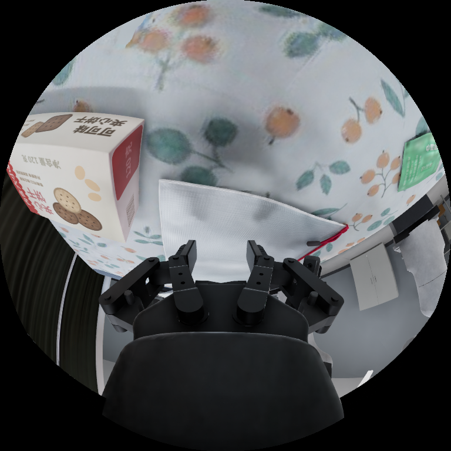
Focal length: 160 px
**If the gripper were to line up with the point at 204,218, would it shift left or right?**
My answer: left.

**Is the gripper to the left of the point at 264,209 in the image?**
Yes.

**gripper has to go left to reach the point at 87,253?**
Yes.

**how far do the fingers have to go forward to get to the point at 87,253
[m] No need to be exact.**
0.12 m ahead.

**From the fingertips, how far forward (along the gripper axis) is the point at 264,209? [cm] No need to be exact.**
About 1 cm along the axis.

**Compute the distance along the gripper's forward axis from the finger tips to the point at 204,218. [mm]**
20 mm in the pointing direction.

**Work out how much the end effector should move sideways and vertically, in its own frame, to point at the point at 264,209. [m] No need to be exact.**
It's 0.04 m to the right and 0.04 m up.

